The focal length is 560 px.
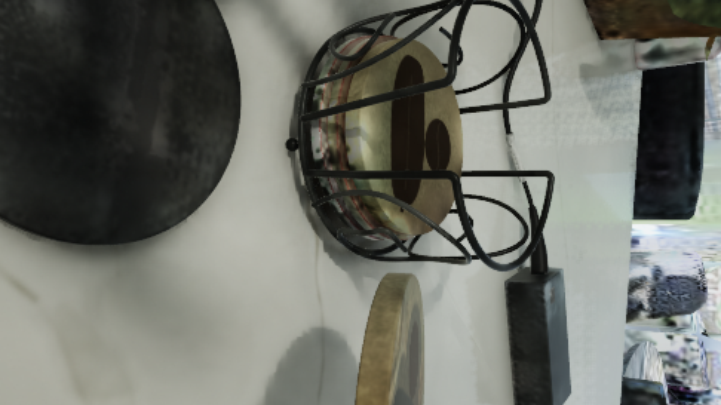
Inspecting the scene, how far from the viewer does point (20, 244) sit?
0.163 m

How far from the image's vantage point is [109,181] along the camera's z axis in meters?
0.179

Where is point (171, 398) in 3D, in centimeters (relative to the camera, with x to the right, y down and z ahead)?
(-6.9, 7.1, 20.1)

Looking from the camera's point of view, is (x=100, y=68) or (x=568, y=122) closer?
(x=100, y=68)

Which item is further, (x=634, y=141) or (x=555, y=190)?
(x=634, y=141)

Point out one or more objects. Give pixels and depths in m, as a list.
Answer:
- wire basket (454, 42): 0.207 m
- black power adapter (549, 343): 0.426 m

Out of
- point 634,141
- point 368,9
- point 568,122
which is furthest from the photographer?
point 634,141

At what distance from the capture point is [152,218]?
191 millimetres

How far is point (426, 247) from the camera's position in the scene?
1.140 feet

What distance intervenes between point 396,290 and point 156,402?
0.097 meters

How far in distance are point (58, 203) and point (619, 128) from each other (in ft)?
2.380

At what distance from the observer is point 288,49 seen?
10.05 inches

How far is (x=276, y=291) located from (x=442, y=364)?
16.1 centimetres

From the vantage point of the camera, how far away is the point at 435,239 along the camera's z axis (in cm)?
35.6

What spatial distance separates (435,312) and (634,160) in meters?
0.587

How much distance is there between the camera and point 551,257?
0.528 metres

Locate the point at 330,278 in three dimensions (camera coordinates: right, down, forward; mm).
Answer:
(-15, 37, 274)

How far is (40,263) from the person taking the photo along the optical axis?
0.548ft
